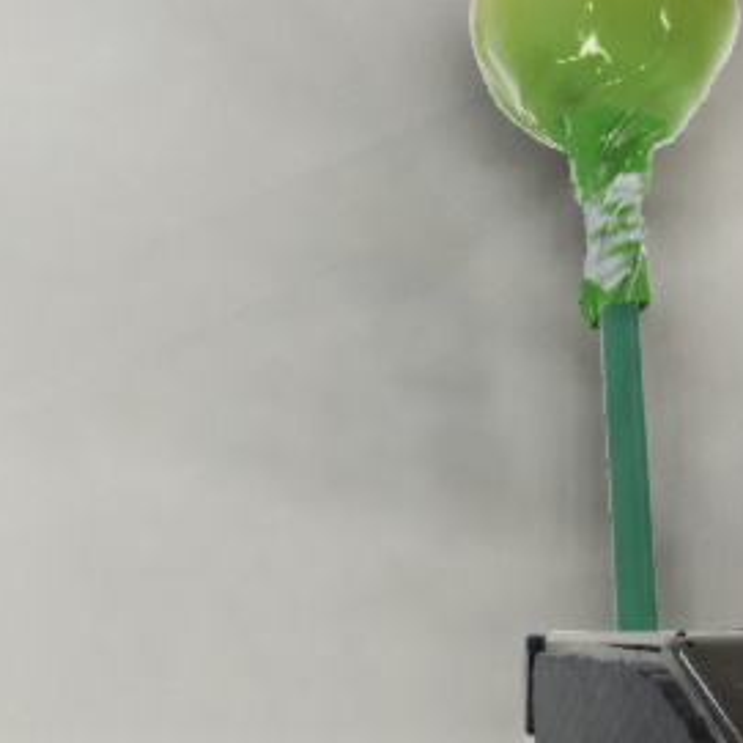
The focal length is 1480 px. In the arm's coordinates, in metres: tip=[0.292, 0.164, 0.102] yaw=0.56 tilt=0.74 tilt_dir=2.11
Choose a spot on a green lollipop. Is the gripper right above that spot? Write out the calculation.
Green lollipop: pixel (593, 94)
Where the gripper would land: below the image
Offset right in the image ~ 0.036 m
Offset up in the image ~ 0.066 m
Image right, in the arm's axes = (cos(yaw), sin(yaw)) = (cos(0.56), sin(0.56)) = (0.847, 0.531)
Image up, in the arm's axes = (-sin(yaw), cos(yaw)) = (-0.531, 0.847)
Move = offset right * image right + offset up * image up = 0.036 * (0.847, 0.531) + 0.066 * (-0.531, 0.847) = (-0.005, 0.075) m
New position = tip + move = (0.292, 0.164) + (-0.005, 0.075) = (0.287, 0.239) m
Distance to move = sqrt((-0.005)**2 + 0.075**2) = 0.075 m
Lined up (within 0.02 m)? 0.075 >= 0.02, so no
